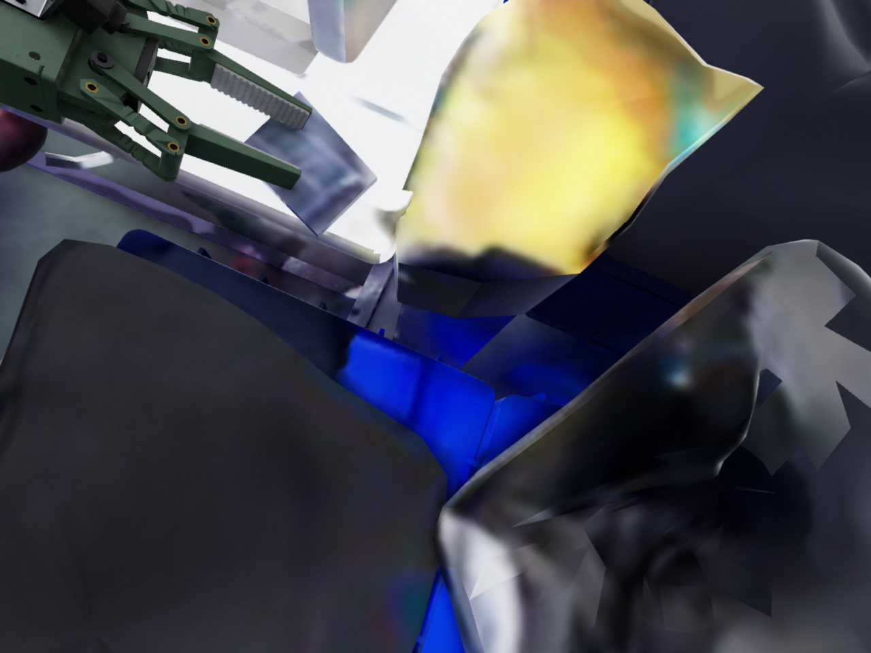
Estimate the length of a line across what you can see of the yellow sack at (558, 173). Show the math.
Physical span: about 22.8 cm
Opposite edges: (447, 66), (621, 234)
Span in pixels = sqrt((621 - 447)^2 + (234 - 66)^2) = 242 px
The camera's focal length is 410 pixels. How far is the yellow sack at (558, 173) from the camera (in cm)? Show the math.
Distance = focal length * physical span / span in pixels = 410 * 22.8 / 242 = 38.6 cm
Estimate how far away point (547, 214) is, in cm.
35.3
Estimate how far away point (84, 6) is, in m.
0.21
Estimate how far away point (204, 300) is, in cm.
45.9
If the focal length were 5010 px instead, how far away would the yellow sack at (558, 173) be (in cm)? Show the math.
Distance = focal length * physical span / span in pixels = 5010 * 22.8 / 242 = 472.0 cm
